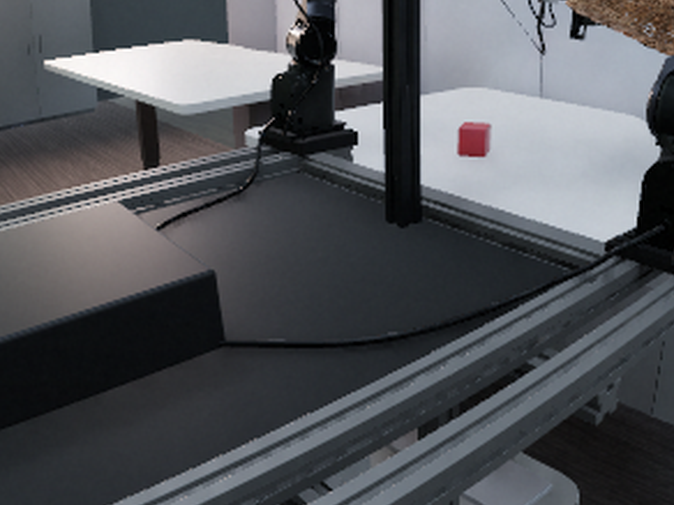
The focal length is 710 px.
Measured from the camera, the spot at pixel x=363, y=199 is 0.903 meters away.
By my estimate, the spot at pixel x=628, y=185 is 0.998 meters from the camera.
Out of the spot at pixel x=598, y=185 and the spot at pixel x=257, y=379, the one further from the camera is the spot at pixel x=598, y=185.
